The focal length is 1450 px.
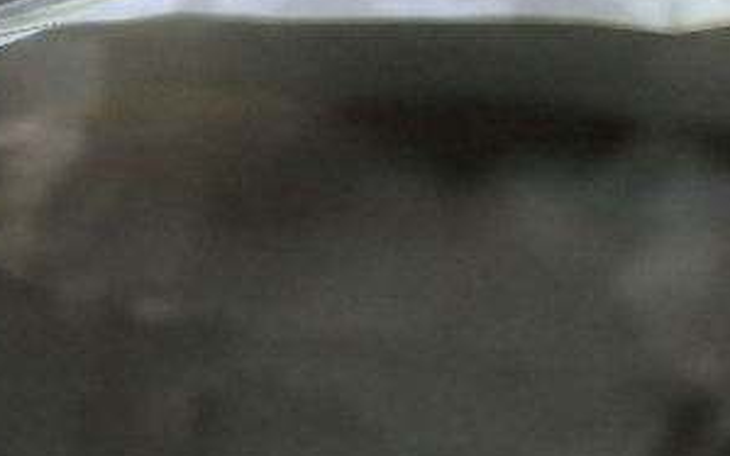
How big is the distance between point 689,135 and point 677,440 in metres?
0.017

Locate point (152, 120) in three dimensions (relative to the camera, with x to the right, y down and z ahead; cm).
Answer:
(-0.9, -0.4, 6.1)

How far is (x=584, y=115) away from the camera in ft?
0.209

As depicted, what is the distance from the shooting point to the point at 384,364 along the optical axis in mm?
67

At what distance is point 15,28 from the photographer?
0.265 feet

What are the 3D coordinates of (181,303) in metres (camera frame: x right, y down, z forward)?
(-0.008, 0.003, 0.062)

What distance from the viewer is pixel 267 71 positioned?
6.1cm

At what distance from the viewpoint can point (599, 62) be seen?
0.206ft

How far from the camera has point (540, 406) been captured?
71 mm

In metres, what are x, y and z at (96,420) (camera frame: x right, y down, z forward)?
(-0.012, 0.009, 0.067)

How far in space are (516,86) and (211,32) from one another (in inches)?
0.53

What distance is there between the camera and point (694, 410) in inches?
2.84

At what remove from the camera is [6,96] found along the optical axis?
6.2cm

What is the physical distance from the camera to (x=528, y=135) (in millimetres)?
64
